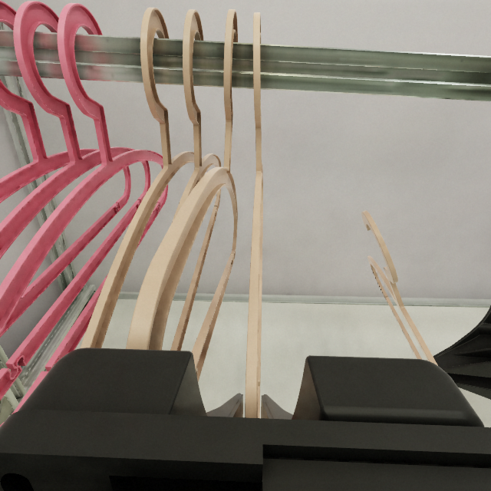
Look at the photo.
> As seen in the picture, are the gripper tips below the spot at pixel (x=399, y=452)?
nope
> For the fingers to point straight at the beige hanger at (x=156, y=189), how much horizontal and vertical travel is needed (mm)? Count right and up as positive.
-84, 62
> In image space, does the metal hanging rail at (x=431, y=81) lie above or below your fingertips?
above
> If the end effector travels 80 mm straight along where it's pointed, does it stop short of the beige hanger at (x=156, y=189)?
yep
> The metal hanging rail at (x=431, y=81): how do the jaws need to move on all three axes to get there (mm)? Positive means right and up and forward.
136, 143, 181
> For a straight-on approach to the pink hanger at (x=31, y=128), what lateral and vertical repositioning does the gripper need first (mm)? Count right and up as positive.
-200, 108
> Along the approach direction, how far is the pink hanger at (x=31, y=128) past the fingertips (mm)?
184
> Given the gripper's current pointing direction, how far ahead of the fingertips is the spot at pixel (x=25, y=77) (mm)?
141
